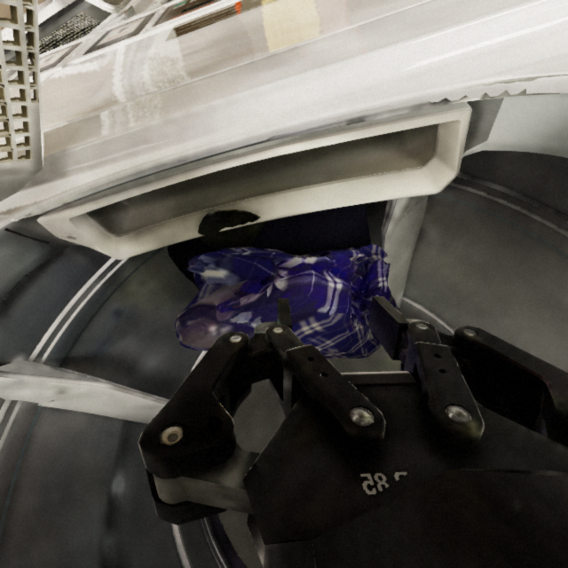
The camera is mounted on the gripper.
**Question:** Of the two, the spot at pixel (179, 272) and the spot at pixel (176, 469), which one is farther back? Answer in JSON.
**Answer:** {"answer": "spot at pixel (179, 272)"}

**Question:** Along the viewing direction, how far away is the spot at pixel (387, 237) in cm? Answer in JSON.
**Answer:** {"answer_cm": 36.0}

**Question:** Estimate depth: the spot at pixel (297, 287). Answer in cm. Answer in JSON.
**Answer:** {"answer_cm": 26.4}

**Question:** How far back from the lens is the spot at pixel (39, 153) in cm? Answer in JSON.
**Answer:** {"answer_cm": 18.6}

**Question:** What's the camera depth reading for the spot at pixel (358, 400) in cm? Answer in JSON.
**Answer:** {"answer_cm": 7.3}

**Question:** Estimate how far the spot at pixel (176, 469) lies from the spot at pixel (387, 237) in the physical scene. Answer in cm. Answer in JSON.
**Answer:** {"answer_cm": 35.5}

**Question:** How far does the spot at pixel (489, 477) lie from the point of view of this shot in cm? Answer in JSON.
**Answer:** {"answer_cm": 3.6}

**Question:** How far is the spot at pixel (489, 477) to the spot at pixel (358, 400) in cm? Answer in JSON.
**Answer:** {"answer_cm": 3.9}

